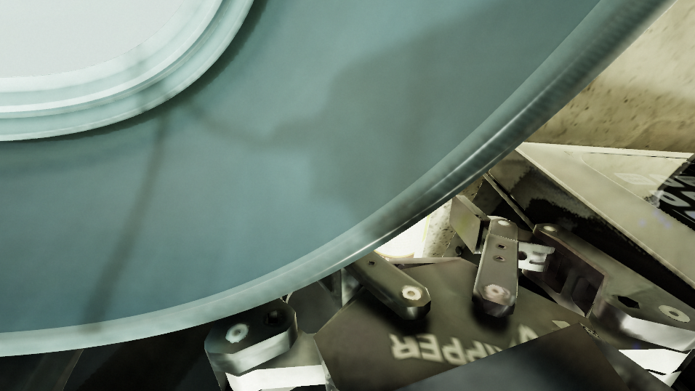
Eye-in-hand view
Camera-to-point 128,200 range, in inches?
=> 3.8 inches
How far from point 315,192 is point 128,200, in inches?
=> 3.2 inches
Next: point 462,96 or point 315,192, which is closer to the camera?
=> Point 462,96
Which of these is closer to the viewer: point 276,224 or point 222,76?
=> Point 276,224
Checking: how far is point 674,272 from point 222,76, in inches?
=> 7.5 inches
